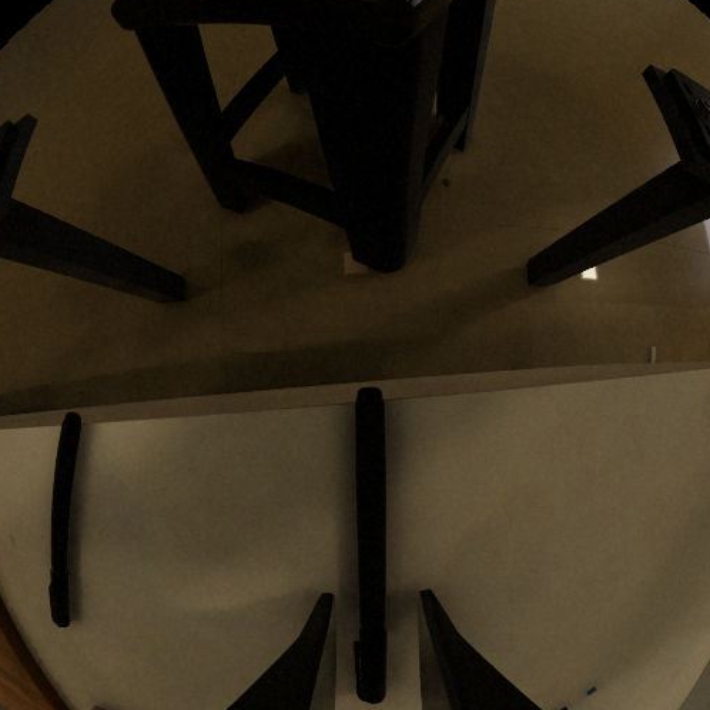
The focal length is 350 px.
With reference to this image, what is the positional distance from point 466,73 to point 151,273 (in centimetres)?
51.2

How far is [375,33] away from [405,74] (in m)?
0.048

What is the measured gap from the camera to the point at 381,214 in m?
0.373

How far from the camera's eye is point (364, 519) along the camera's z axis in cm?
10.5

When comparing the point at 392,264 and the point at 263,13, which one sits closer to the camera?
the point at 263,13

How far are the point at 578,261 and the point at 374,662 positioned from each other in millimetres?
462

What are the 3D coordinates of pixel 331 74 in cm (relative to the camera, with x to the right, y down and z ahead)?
(-2.0, -20.7, 19.9)

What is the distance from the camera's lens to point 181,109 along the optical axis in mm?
292

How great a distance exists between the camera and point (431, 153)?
1.307 ft

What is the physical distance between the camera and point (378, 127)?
0.242 metres

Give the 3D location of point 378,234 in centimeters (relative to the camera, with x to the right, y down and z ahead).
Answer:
(2.8, -15.2, 41.9)

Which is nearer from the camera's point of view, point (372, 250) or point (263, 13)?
point (263, 13)

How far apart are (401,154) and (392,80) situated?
3.55 inches

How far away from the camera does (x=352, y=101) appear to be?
0.723 ft

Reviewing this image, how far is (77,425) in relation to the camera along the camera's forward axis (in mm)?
115

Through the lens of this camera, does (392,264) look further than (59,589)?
Yes

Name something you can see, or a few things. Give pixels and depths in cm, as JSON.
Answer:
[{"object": "black cylinder", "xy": [375, 659], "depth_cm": 10.0}, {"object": "black pen", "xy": [369, 498], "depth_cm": 10.4}, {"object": "dark stool", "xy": [401, 6], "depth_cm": 12.4}]

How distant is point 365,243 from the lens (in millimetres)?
458
